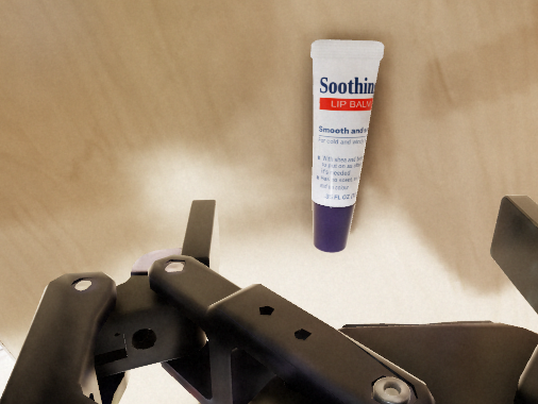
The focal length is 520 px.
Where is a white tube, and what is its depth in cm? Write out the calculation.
Position in the image: (350, 65)
Endpoints: (347, 40), (347, 205)
Apparent size = 205 - 40 = 165 px
Real size ~ 6.3 cm
Depth = focal length * real size / apparent size = 520 * 6.3 / 165 = 19.9 cm
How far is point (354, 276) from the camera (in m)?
0.25
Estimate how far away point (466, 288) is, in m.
0.25
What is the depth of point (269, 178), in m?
0.22
